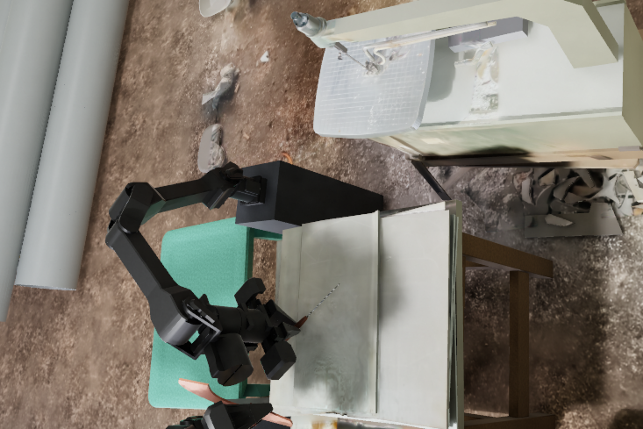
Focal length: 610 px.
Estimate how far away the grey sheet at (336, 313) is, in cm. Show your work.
Actual size ~ 34.9 cm
Edge pixels: (335, 409), (338, 218)
Size in the image = sqrt((338 - 335)**2 + (409 - 218)**2) = 191 px
Depth = focal length * actual size / size in the image = 610 * 34.9 / 191 = 111.5 cm
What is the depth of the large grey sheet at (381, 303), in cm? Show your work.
Actual size ~ 34.8 cm
Edge pixels: (380, 419), (382, 217)
Size in the image = sqrt((382 - 380)**2 + (419 - 217)**2) = 202 px
Depth = focal length * actual size / size in the image = 610 * 34.8 / 202 = 105.1 cm
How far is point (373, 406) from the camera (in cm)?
104.1
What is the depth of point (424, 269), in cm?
104.5
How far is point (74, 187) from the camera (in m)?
2.432
